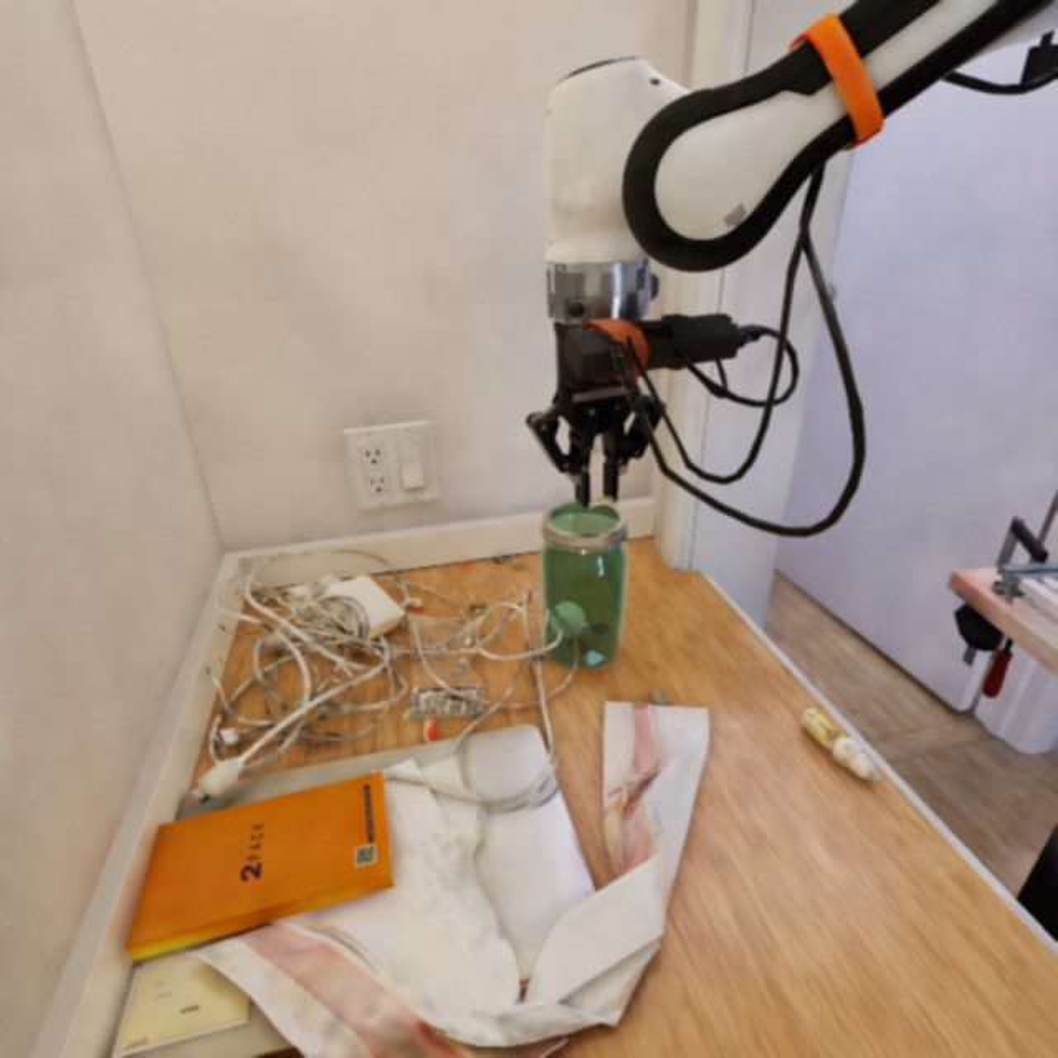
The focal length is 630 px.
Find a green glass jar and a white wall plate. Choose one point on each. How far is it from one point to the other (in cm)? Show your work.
Green glass jar: pixel (586, 572), depth ≈ 62.6 cm
White wall plate: pixel (366, 470), depth ≈ 81.7 cm
Offset in the image plane ≈ 29.1 cm
Depth offset = 81.7 - 62.6 = 19.1 cm
Distance = √(offset in the image plane² + depth offset²) = √(29.1² + 19.1²) = 34.8 cm
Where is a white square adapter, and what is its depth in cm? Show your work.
Location: (367, 594)
Opposite edges: (341, 581), (389, 629)
Span in the image = √((389 - 341)² + (629 - 581)²) = 68 px
Real span ≈ 7.8 cm
Distance from the camera = focal length × real span / span in the image = 630 × 7.8 / 68 = 72.3 cm
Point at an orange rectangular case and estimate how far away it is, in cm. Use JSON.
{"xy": [242, 873], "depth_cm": 44.9}
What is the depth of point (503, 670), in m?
0.693
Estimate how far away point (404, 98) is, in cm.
65.8
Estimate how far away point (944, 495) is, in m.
1.572
